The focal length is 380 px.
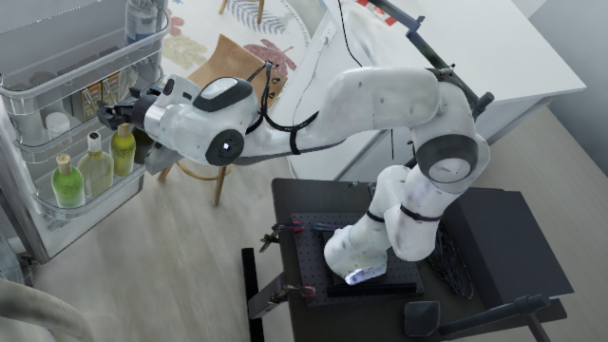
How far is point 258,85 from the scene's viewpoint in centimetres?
170.9

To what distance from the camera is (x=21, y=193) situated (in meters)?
1.027

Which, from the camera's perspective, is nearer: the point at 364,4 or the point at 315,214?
the point at 315,214

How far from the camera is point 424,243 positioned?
0.878m

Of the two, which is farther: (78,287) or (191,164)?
(191,164)

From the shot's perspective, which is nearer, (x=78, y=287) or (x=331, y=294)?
(x=331, y=294)

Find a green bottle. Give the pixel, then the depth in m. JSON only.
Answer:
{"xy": [66, 174], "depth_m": 0.948}

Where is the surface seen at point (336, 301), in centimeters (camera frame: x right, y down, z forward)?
(10.0, 40.0, 115.9)

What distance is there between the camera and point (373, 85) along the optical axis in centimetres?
60.9

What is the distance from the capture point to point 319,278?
3.864ft

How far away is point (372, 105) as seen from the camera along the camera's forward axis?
61.1 cm

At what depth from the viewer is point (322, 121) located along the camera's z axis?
672 mm

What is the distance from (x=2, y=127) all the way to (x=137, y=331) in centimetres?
109.3

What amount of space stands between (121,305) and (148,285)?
130 mm

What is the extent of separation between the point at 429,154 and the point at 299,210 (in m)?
0.722

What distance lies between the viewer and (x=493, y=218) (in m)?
1.545

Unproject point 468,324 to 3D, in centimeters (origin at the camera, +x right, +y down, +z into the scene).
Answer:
(50.3, 46.8, 115.4)

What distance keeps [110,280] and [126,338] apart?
252mm
